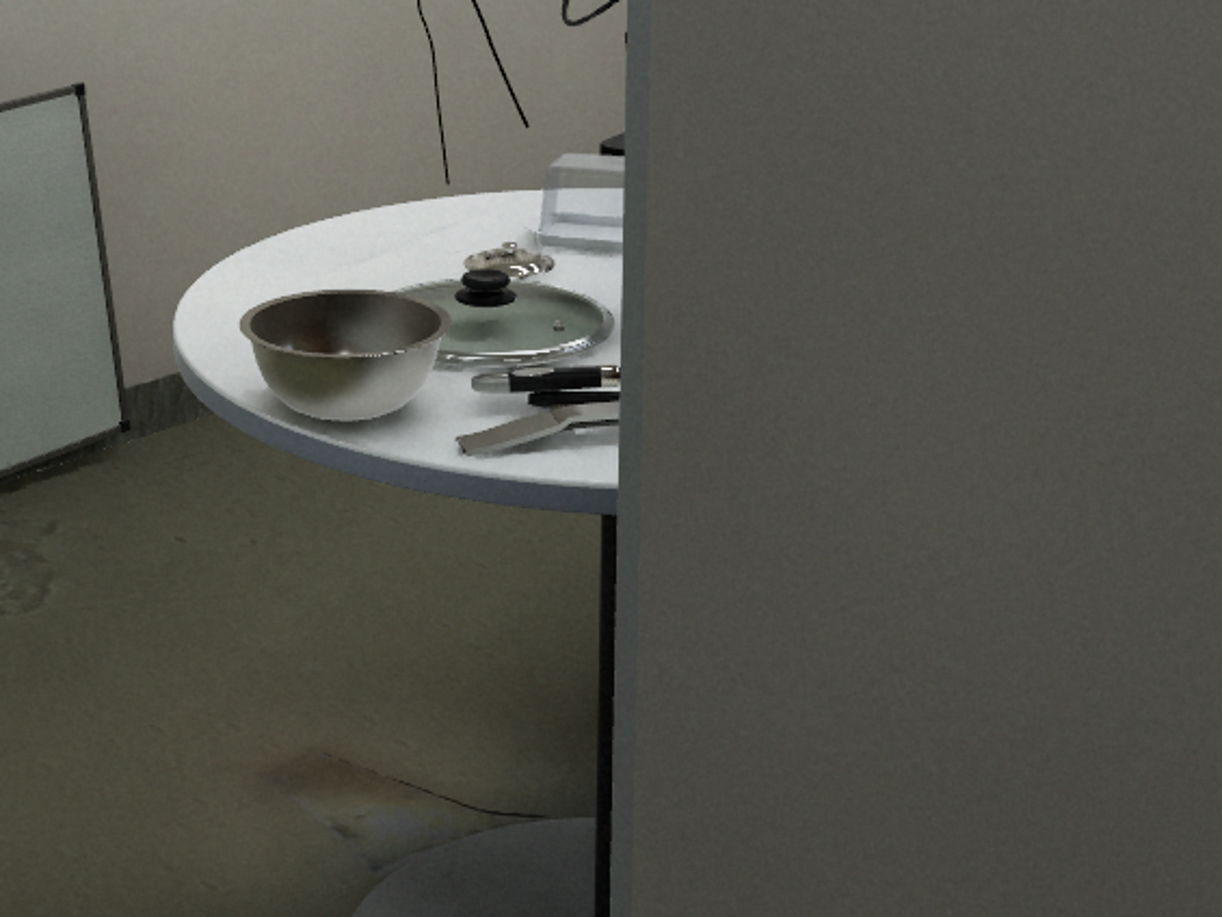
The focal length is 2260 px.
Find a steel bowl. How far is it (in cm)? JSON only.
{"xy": [314, 360], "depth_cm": 189.7}
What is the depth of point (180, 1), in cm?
387.2
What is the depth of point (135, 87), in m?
3.839
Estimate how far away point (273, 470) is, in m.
3.826
